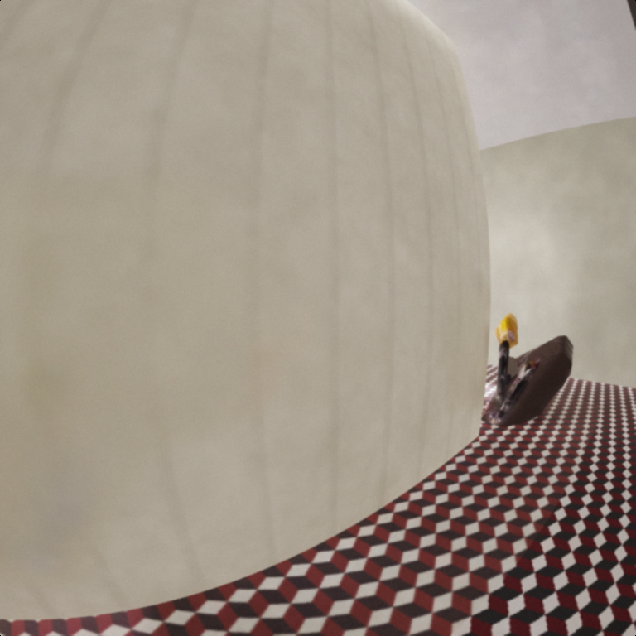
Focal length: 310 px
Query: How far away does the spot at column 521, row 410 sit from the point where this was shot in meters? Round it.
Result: approximately 1.7 m
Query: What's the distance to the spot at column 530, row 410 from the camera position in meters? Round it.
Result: approximately 1.7 m
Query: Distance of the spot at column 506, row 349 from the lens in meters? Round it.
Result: approximately 1.7 m
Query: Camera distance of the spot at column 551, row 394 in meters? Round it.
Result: approximately 1.7 m
